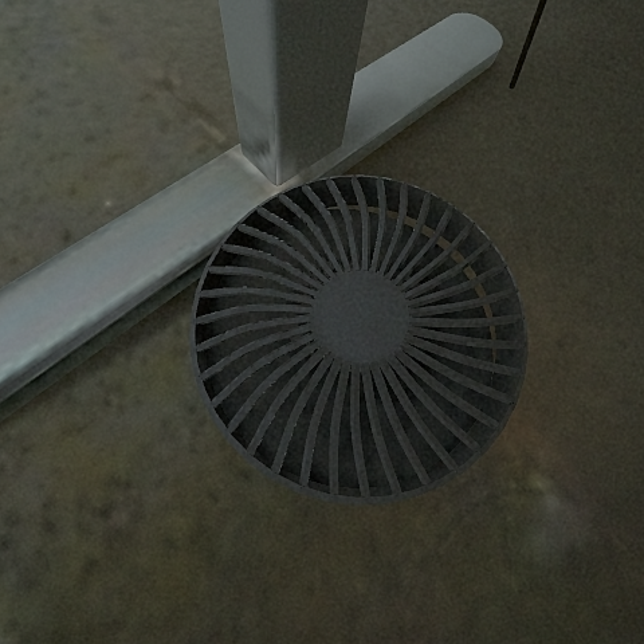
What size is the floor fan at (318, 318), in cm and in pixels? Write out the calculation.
True span ≈ 20.3 cm
Opposite edges: (206, 263), (511, 415)
Apparent span = sqrt((511 - 206)^2 + (415 - 263)^2) = 341 px
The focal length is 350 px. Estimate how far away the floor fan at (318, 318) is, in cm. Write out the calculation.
Distance = focal length * true span / apparent span = 350 * 20.3 / 341 = 20.8 cm
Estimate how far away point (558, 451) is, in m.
0.28
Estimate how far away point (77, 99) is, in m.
0.34
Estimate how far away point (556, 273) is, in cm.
33.9
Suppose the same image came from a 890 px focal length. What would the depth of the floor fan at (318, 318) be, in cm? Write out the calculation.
Distance = focal length * true span / apparent span = 890 * 20.3 / 341 = 53.0 cm
